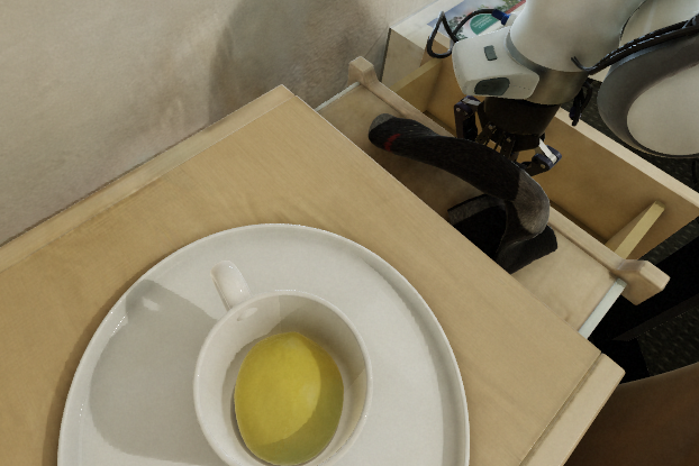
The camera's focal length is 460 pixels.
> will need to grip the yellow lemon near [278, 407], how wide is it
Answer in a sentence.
A gripper closing on the yellow lemon near [278, 407] needs an opening of about 0.064 metres.
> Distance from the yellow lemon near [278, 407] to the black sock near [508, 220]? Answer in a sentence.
The direct distance between the black sock near [508, 220] and the yellow lemon near [278, 407] works out to 0.251 metres.
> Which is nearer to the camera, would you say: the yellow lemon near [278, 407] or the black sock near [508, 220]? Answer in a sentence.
Looking at the yellow lemon near [278, 407] and the black sock near [508, 220], the camera sits closer to the yellow lemon.
